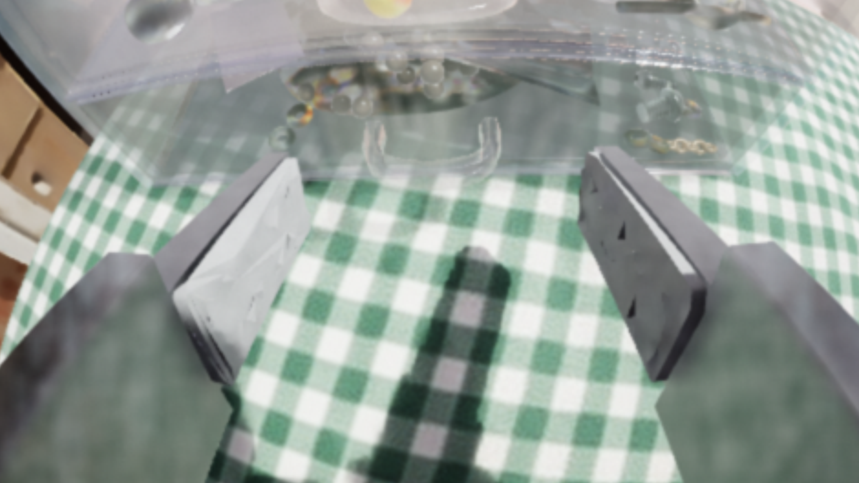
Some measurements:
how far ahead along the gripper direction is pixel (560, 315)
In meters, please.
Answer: 0.007 m
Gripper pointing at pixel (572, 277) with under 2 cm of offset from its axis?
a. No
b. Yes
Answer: a.
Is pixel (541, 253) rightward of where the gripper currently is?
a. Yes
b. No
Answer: a.
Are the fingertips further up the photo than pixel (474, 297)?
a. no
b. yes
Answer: b.
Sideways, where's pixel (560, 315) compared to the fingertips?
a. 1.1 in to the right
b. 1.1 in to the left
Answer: a.
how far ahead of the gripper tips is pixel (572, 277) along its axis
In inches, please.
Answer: 0.6 in
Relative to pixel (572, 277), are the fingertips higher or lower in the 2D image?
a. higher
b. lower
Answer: a.
